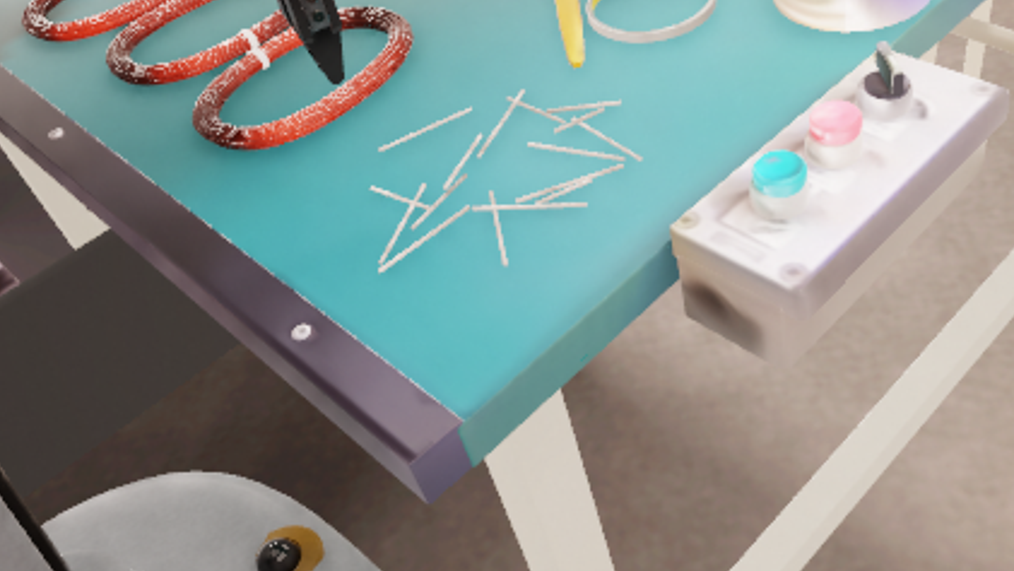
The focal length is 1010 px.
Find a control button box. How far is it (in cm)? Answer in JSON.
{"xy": [846, 242], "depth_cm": 44.0}
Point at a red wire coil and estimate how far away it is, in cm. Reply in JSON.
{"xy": [34, 15], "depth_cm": 73.4}
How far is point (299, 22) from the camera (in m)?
0.478
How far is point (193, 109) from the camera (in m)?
0.611
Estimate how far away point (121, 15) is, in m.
0.718
